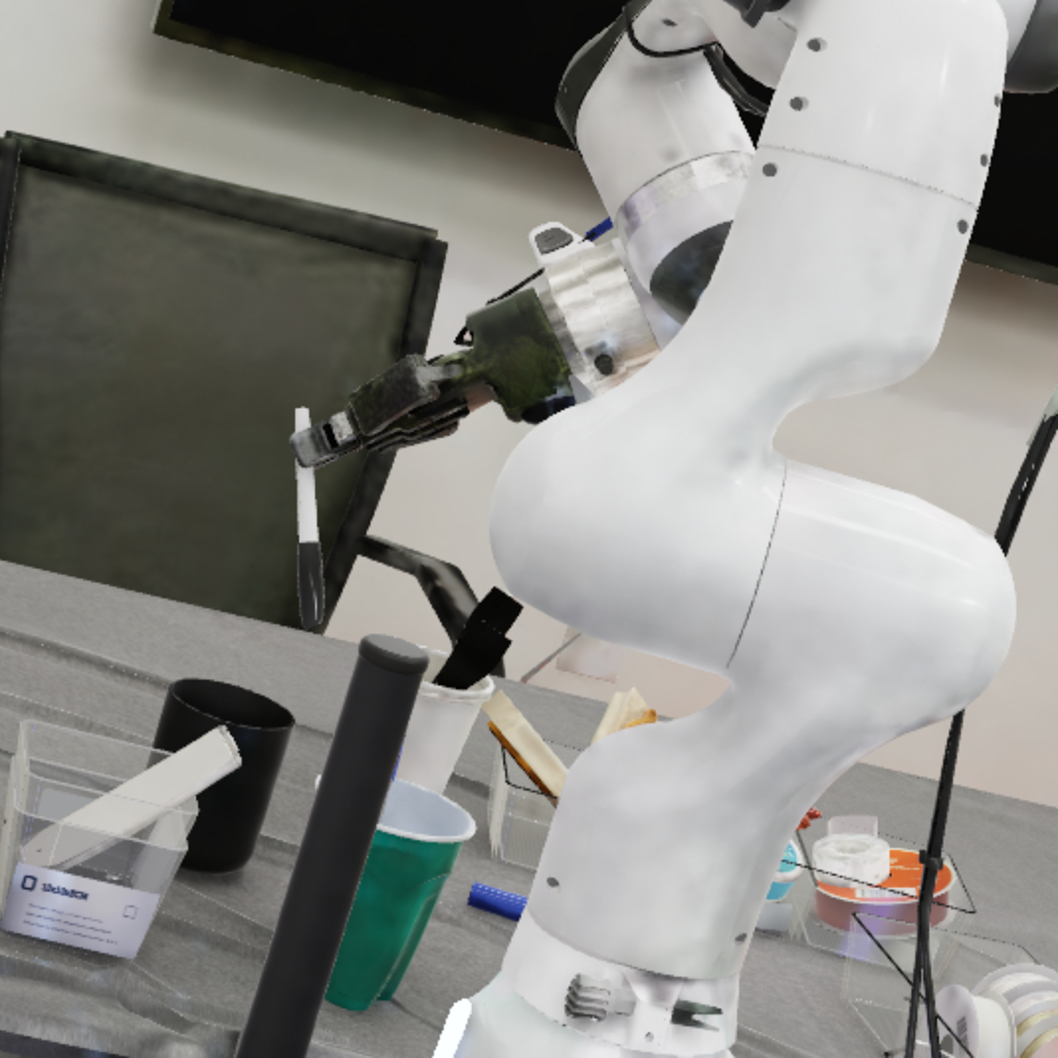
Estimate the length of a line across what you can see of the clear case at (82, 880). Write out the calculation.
Actual size ≈ 9.8 cm
Edges: (2, 841), (154, 915)
Size in pixels = sqrt((154 - 2)^2 + (915 - 841)^2) = 169 px
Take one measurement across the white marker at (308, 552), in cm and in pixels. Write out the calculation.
Actual size ≈ 9.9 cm
Edges: (303, 467), (313, 625)
Size in pixels = sqrt((313 - 303)^2 + (625 - 467)^2) = 158 px
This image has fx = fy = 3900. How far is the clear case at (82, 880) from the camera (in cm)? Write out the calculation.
Depth = focal length * actual size / size in pixels = 3900 * 9.8 / 169 = 226.2 cm
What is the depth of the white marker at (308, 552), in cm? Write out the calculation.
Depth = focal length * actual size / size in pixels = 3900 * 9.9 / 158 = 244.4 cm
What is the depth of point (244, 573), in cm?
372.8
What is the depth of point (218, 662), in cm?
288.7
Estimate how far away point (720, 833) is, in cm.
185.2
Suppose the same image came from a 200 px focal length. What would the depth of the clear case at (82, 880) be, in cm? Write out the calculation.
Depth = focal length * actual size / size in pixels = 200 * 9.8 / 169 = 11.6 cm
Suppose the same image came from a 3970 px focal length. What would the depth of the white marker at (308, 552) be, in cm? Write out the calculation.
Depth = focal length * actual size / size in pixels = 3970 * 9.9 / 158 = 248.8 cm
